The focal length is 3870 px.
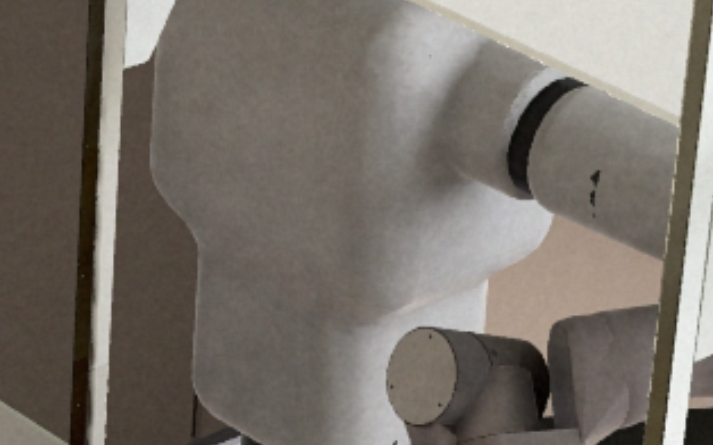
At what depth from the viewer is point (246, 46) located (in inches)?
104.00

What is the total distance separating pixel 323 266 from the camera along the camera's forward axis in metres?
2.648

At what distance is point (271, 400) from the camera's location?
9.059 ft

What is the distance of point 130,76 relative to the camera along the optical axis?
3.884m

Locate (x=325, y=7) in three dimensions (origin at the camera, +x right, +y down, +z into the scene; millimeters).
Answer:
(-20, -144, 2596)

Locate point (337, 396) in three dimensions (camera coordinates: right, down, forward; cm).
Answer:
(-1.4, 12.2, 271.8)

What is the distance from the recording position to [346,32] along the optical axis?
2.579 m

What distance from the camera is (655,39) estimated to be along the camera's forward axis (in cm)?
178.9

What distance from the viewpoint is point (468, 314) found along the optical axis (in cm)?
276.2

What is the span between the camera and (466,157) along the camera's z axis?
2.578m

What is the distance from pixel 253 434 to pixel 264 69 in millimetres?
303

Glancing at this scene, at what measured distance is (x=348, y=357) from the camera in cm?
270.3

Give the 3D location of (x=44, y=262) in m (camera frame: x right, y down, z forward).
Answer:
(-0.315, 0.040, 3.896)
